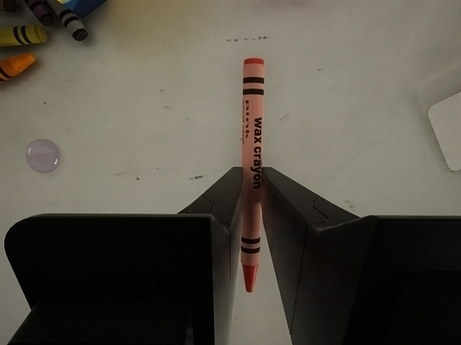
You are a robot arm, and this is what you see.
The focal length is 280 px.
For alignment with the translucent gem at (40,161), the direction of travel is left.
The axial distance from the jaws to the translucent gem at (40,161) is 4.1 centimeters.
The side-to-side move that centers the gripper on the yellow crayon at (25,34) is 11.3 centimeters to the left.
The gripper-frame move from the fingertips to the orange crayon at (6,70) is 12.5 centimeters to the left, 3.5 centimeters up and 5.7 centimeters forward.
In the end effector's own frame, reaching the purple crayon at (39,13) takes a move of 10.4 centimeters to the left, 6.2 centimeters up and 6.4 centimeters forward.
